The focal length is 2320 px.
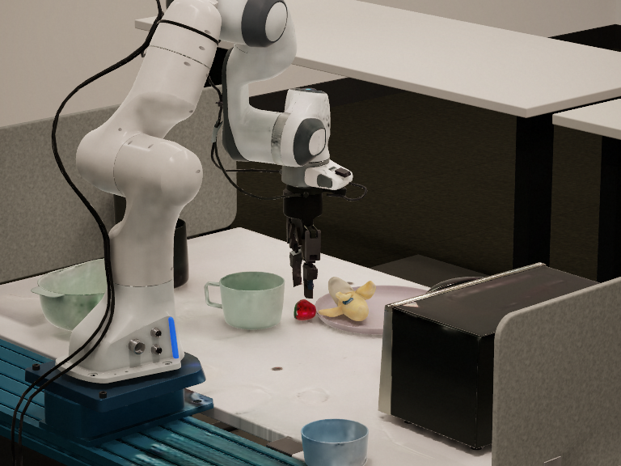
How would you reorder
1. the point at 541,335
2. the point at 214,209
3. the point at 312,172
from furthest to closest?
1. the point at 214,209
2. the point at 312,172
3. the point at 541,335

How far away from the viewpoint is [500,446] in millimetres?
3538

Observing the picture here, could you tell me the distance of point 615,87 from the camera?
578.0 cm

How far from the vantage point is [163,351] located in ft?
12.85

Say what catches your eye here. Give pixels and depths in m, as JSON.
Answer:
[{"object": "green cup", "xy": [256, 301], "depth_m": 4.401}, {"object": "banana", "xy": [352, 307], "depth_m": 4.441}]

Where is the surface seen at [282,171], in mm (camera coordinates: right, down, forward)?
(-53, -117, 4390)

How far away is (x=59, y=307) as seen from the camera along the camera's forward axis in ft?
14.24

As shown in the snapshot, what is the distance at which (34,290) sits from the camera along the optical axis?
4343mm

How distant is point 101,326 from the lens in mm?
3868

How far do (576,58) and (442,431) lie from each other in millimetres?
2443

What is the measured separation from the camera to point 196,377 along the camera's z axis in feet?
12.89

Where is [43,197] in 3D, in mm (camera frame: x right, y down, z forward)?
(-545, -72, 4738)

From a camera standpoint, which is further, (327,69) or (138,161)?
(327,69)

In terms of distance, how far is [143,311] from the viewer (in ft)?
12.75

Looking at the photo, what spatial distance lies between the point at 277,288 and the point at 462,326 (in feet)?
2.28

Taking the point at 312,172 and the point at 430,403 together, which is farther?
the point at 312,172

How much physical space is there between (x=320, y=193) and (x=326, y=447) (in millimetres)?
799

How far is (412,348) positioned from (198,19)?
65.2cm
